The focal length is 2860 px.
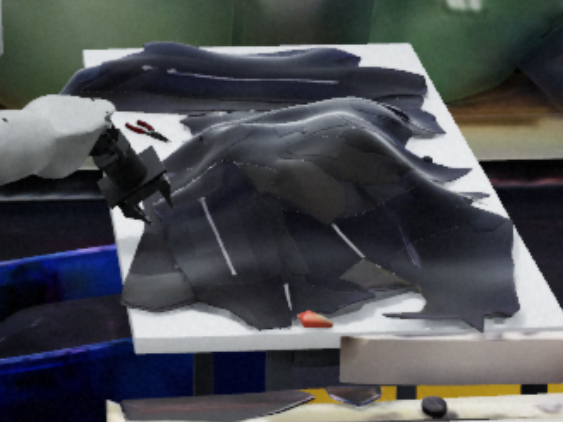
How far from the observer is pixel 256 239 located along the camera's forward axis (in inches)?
169.56

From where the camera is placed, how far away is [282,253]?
14.001 feet

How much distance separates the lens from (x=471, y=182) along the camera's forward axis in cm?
467.8

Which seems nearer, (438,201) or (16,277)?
(438,201)

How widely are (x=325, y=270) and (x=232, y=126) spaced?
0.528 meters

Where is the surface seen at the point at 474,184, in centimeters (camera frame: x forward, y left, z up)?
(467.1, -31.5, 4.3)

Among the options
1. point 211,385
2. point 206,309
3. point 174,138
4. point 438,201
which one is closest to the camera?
point 206,309

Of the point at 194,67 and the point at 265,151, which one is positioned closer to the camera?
the point at 265,151

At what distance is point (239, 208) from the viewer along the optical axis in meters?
4.401

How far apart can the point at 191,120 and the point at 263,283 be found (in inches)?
30.88

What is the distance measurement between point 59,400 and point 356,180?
1147 millimetres

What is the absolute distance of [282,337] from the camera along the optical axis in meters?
4.077

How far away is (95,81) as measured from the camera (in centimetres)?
505.8

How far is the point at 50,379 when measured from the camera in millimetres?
5318

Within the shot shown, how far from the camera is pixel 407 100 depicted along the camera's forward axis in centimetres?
504.3

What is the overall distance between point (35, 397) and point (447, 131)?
0.970 metres

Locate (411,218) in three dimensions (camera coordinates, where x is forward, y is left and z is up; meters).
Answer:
(4.394, -0.199, -0.012)
